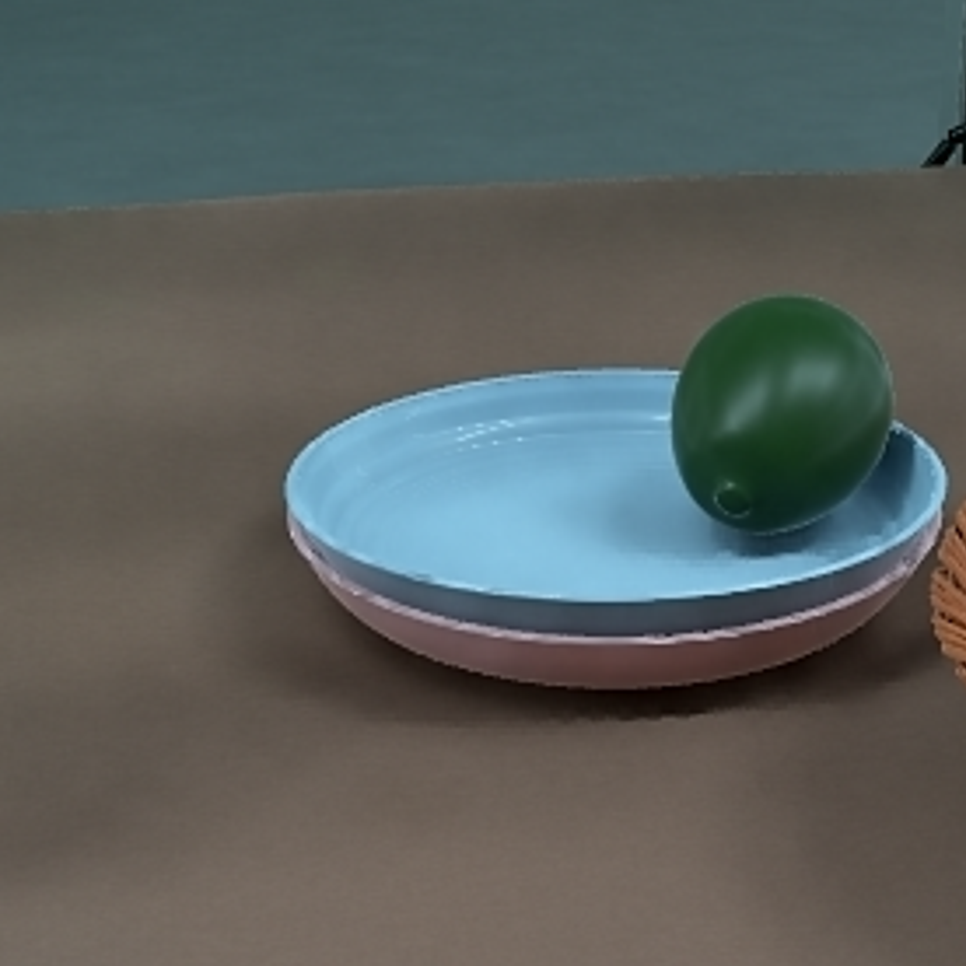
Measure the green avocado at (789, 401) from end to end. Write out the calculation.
True size: about 7.5 cm
Opposite edges: (693, 498), (864, 327)
Size in pixels = sqrt((864 - 693)^2 + (498 - 327)^2) = 242 px
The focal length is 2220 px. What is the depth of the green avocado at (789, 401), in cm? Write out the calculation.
Depth = focal length * true size / size in pixels = 2220 * 7.5 / 242 = 68.8 cm
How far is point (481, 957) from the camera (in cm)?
50.7
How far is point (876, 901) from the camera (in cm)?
52.7
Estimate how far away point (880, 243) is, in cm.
101.1
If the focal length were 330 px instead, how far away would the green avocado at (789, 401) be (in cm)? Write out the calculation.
Depth = focal length * true size / size in pixels = 330 * 7.5 / 242 = 10.2 cm
